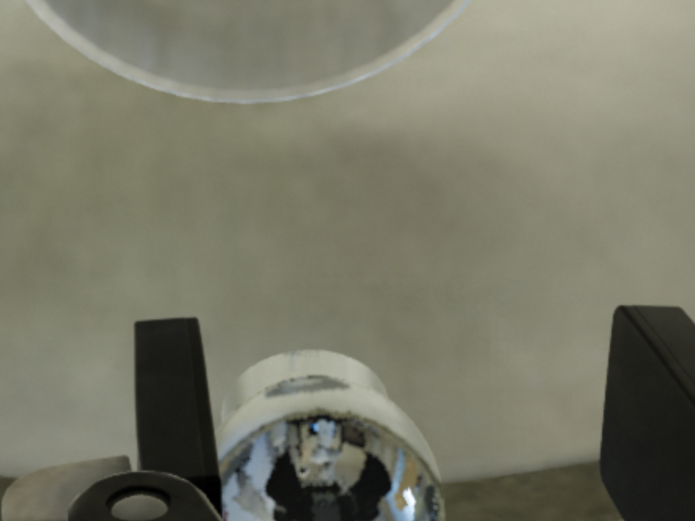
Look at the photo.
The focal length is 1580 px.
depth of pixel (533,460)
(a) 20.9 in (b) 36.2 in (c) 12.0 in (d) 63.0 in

(c) 12.0 in

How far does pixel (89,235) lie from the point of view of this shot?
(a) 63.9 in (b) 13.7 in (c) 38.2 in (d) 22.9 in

(b) 13.7 in

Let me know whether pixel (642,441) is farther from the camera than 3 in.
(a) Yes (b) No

(a) Yes

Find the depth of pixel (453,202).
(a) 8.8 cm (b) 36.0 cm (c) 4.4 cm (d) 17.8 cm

(b) 36.0 cm

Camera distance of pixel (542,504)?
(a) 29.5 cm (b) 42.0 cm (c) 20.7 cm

(a) 29.5 cm

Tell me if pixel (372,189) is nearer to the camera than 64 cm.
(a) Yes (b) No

(a) Yes

